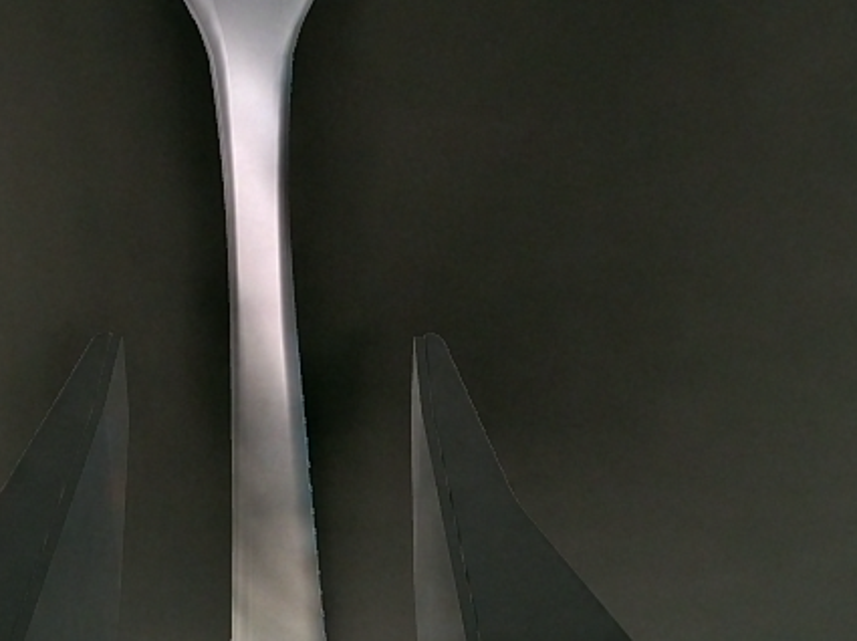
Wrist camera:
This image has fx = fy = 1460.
Q: Sideways and up-down adjustment to point the claw at the spot at pixel (595, 565)? Give it in inches. Just the number. Count left and up as positive.
A: (-1.6, -1.5)
Q: How far are the fingers' ends from the spot at pixel (583, 414)? Give it in inches. Just the number.
A: 1.6
Q: remaining end effector advance to the spot at pixel (595, 565)? Give it in inches. Just the number.
A: 0.6
